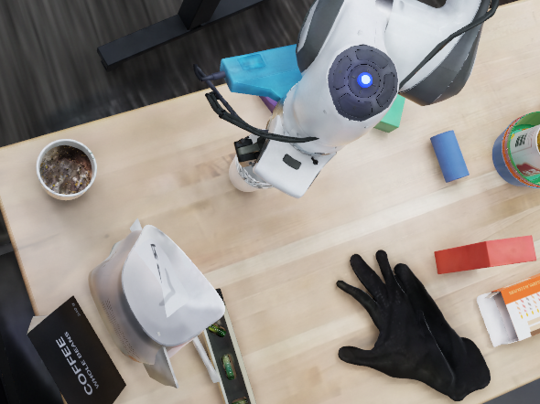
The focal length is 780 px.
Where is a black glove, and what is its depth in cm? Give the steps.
Location: (427, 345)
Edge pixels: (366, 366), (437, 305)
Span in pixels = √((437 - 366)² + (366 - 305)²) = 94 px
Physical span ≈ 14.8 cm
Depth = focal length × physical span / span in pixels = 780 × 14.8 / 94 = 122.8 cm
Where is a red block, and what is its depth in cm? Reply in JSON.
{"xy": [523, 245], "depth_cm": 108.9}
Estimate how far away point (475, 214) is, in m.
1.248
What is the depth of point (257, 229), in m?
1.162
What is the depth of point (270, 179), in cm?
86.0
